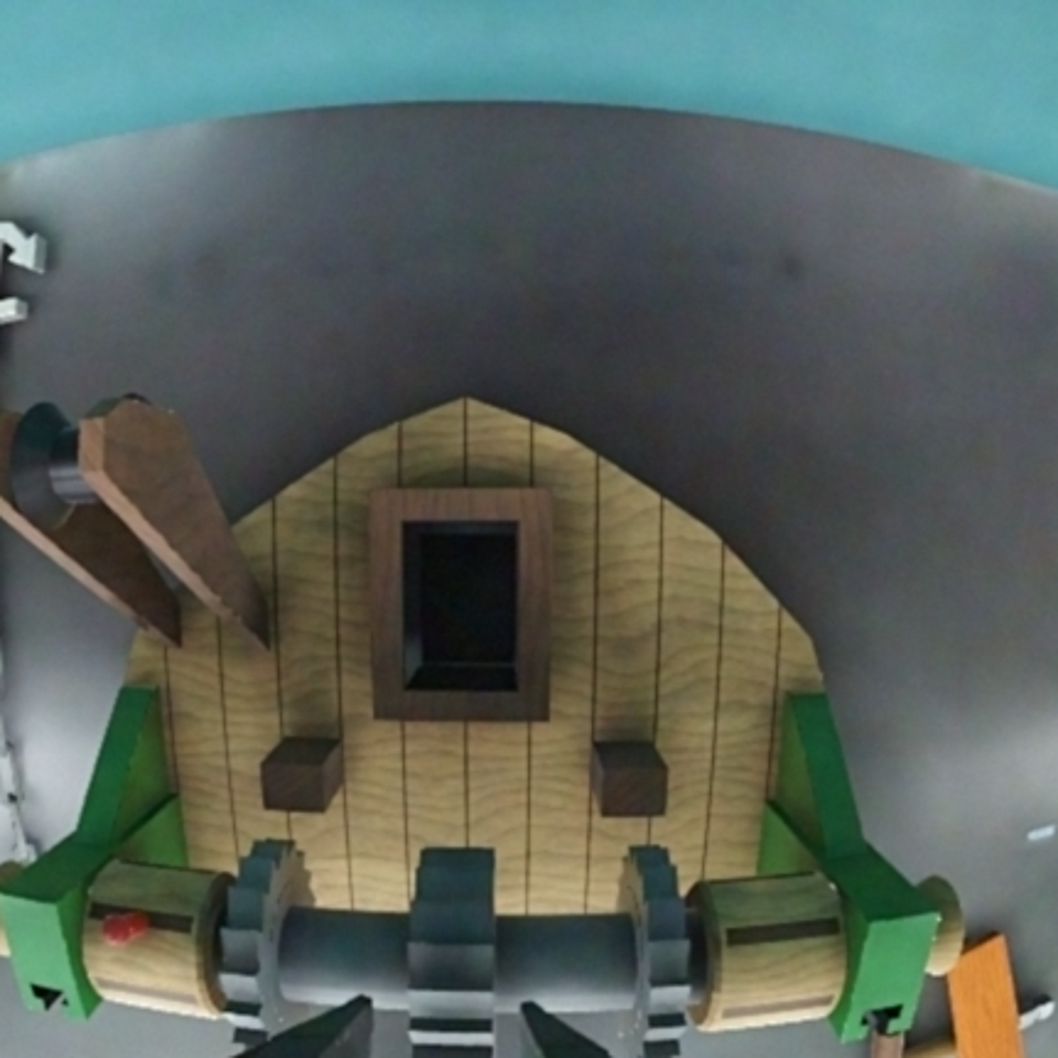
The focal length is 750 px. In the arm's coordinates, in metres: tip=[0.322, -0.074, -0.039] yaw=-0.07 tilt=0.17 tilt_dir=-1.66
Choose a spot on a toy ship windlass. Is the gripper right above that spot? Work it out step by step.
Toy ship windlass: pixel (443, 965)
Where the gripper would land: (450, 1006)
Offset right in the image ≈ -0.002 m
Offset up in the image ≈ 0.010 m
Image right, in the arm's axes = (cos(yaw), sin(yaw)) = (cos(-0.07), sin(-0.07)) = (0.998, -0.070)
Image up, in the arm's axes = (-sin(yaw), cos(yaw)) = (0.070, 0.998)
Move = offset right × image right + offset up × image up = -0.002 × (0.998, -0.070) + 0.010 × (0.070, 0.998) = (-0.001, 0.010) m
New position = tip + move = (0.322, -0.074) + (-0.001, 0.010) = (0.321, -0.064) m
Length of the move = √((-0.001)² + 0.010²) = 0.010 m
Lined up (within 0.02 m)? 0.010 < 0.02, so yes
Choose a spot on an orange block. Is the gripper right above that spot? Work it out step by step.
Orange block: pixel (992, 1012)
Where the gripper would land: (450, 1006)
Offset right in the image ≈ 0.255 m
Offset up in the image ≈ -0.121 m
Image right, in the arm's axes = (cos(yaw), sin(yaw)) = (cos(-0.07), sin(-0.07)) = (0.998, -0.070)
Image up, in the arm's axes = (-sin(yaw), cos(yaw)) = (0.070, 0.998)
Move = offset right × image right + offset up × image up = 0.255 × (0.998, -0.070) + (-0.121) × (0.070, 0.998) = (0.246, -0.139) m
New position = tip + move = (0.322, -0.074) + (0.246, -0.139) = (0.568, -0.213) m
Length of the move = √(0.246² + (-0.139)²) = 0.283 m
Lined up (within 0.02 m)? 0.283 ≥ 0.02, so no
